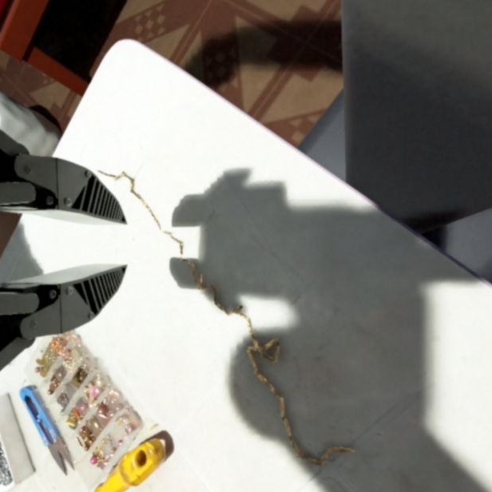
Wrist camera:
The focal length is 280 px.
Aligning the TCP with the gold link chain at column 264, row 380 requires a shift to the right.
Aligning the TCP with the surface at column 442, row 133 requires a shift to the right.
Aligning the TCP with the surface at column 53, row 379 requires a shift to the left.
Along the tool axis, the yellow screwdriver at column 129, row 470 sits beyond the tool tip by 3.9 centimetres.
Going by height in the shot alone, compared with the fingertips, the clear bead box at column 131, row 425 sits lower.
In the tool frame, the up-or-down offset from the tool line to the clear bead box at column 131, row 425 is 16.1 centimetres down.
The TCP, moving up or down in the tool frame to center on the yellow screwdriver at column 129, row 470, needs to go 18.8 centimetres down.
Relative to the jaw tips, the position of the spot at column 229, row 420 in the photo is lower.
